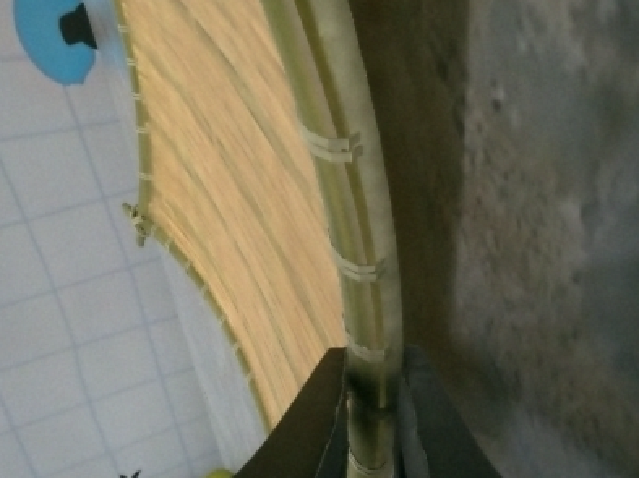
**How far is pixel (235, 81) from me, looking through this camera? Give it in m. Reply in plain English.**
Somewhere near 0.125 metres.

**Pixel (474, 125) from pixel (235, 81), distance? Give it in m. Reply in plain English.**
~0.066 metres

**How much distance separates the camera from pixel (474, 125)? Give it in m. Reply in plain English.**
Roughly 0.074 metres from the viewpoint.

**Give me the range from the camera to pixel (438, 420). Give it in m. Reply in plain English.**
Around 0.070 metres.

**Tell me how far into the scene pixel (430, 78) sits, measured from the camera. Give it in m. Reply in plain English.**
That's 0.079 metres.

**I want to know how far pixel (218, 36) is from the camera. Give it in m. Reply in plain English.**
About 0.128 metres.

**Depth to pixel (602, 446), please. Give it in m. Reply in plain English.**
It's roughly 0.069 metres from the lens.

